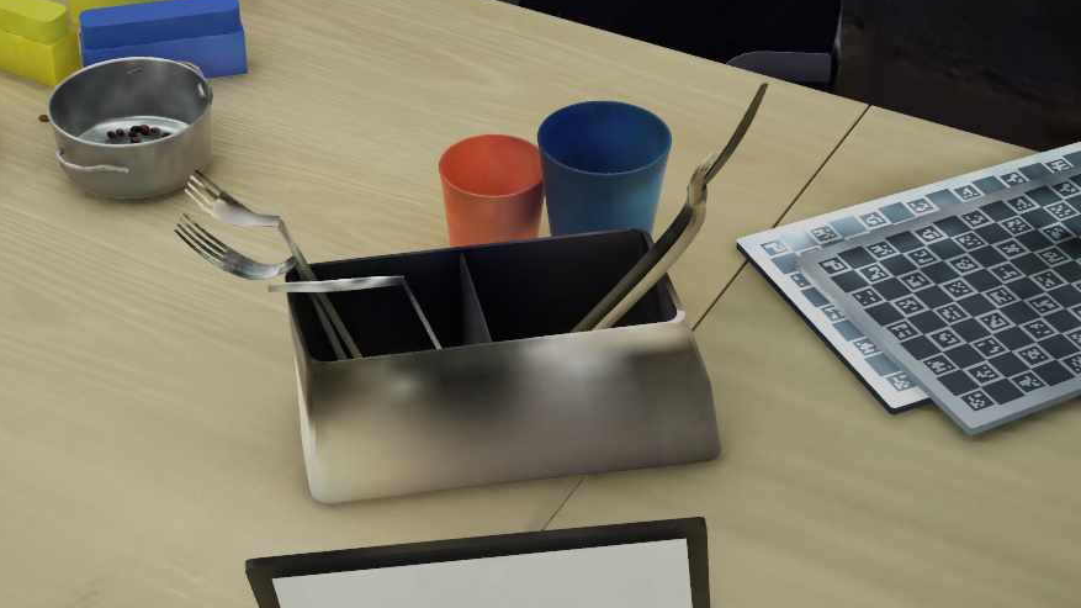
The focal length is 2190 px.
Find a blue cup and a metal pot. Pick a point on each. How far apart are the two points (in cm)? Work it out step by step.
Blue cup: at (608, 176), depth ≈ 139.7 cm
Metal pot: at (163, 104), depth ≈ 166.8 cm
Offset in the image plane ≈ 32.5 cm
Depth offset = 166.8 - 139.7 = 27.1 cm
Straight-line distance = √(offset in the image plane² + depth offset²) = √(32.5² + 27.1²) = 42.3 cm
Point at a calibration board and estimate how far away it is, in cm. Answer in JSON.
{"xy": [949, 270], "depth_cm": 149.4}
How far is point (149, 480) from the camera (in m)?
1.353
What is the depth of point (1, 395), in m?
1.420
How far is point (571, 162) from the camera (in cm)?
148.1
